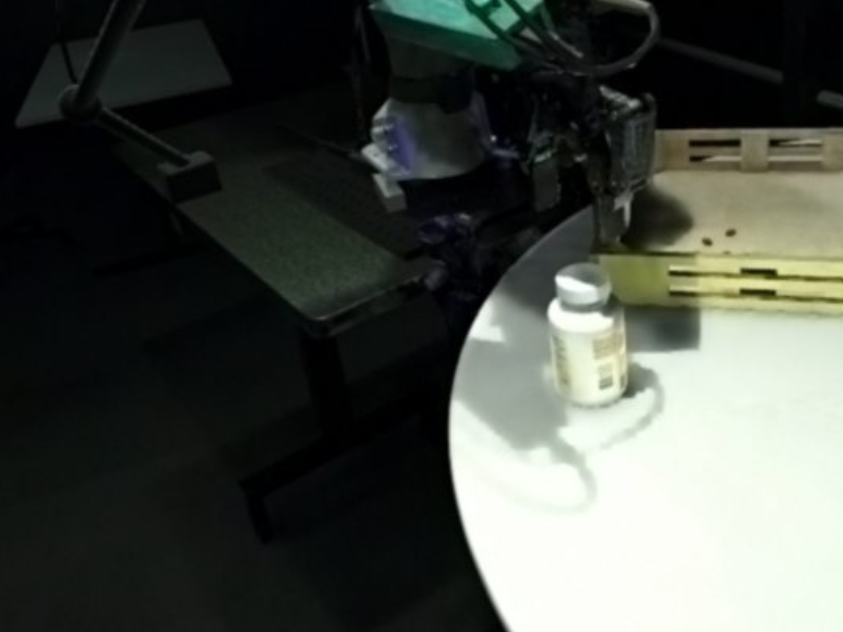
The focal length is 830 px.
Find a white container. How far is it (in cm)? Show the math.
Location: (595, 330)
Edges: (552, 352), (625, 348)
Span in pixels = √((625 − 552)² + (352 − 348)²) = 73 px
Real span ≈ 5.4 cm
Distance = focal length × real span / span in pixels = 830 × 5.4 / 73 = 61.4 cm
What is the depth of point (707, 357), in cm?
66.6
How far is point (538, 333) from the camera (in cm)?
72.1
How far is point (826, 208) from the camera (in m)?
0.862
